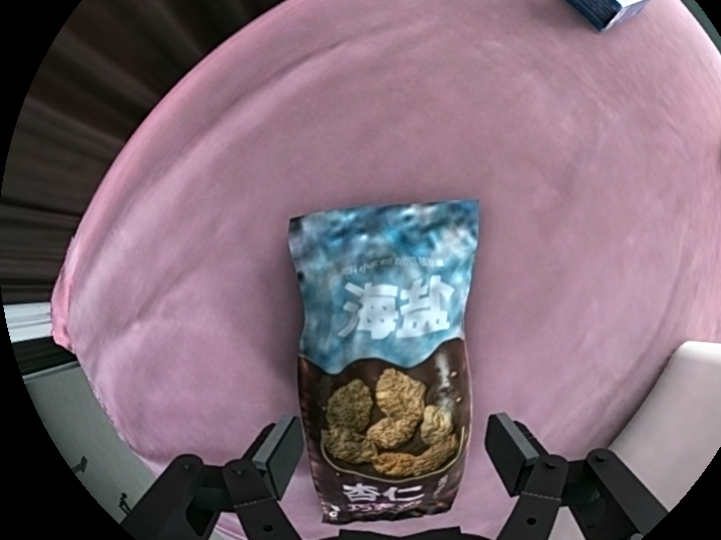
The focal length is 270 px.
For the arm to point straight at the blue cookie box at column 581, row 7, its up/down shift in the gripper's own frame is 12.5 in up.
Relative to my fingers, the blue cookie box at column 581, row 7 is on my right.
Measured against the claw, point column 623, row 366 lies right.
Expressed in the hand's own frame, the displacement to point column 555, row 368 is 3.9 in to the right, 0.5 in up and 1.0 in forward.
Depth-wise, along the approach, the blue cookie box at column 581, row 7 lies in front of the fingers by 0.6 in.
